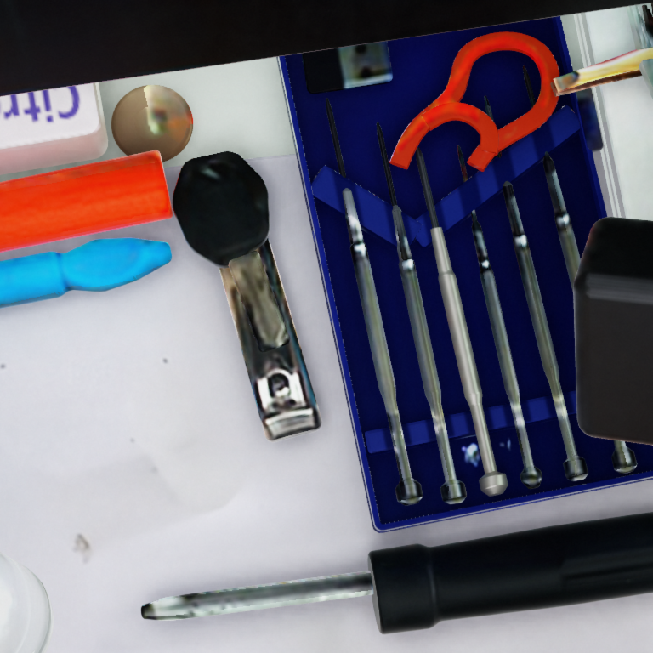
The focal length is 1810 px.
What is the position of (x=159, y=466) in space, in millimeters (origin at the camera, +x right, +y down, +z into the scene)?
(-38, 32, 417)

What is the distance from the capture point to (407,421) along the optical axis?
418 mm

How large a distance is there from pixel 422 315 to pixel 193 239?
56mm

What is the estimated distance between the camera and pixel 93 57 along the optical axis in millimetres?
354

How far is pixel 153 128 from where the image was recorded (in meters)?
0.432

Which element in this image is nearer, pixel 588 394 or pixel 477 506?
pixel 588 394

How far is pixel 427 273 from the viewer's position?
0.425m

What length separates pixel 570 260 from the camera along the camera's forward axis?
42.2 cm

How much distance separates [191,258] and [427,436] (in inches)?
2.74

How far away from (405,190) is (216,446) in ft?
0.246

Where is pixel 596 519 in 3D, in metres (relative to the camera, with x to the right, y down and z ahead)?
(0.061, 0.043, 0.406)

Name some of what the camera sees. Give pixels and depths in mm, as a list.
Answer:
- black handled screwdriver (556, 557): 397 mm
- orange tube (82, 195): 410 mm
- gold tweezers (626, 67): 422 mm
- precision screwdriver (572, 260): 422 mm
- nail clipper (225, 229): 417 mm

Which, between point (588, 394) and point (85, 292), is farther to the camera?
point (85, 292)

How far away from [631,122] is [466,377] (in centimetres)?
7.3

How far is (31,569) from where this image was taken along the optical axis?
1.350ft

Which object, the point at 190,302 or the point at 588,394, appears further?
the point at 190,302

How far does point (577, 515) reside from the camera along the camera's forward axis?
1.369ft

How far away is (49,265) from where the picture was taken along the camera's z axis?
0.418m
